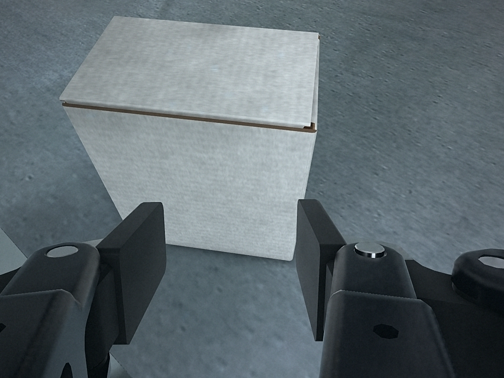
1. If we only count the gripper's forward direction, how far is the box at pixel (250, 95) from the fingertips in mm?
99
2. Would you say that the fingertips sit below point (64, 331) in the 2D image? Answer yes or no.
no
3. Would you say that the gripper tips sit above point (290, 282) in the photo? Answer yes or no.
yes
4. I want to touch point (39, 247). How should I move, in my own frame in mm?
left by 170, then down by 81, then forward by 186
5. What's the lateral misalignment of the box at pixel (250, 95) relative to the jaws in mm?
right by 5
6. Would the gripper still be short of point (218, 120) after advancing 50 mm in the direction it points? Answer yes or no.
yes
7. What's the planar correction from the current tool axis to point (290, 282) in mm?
right by 36, then down by 100
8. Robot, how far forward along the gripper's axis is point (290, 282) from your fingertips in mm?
162
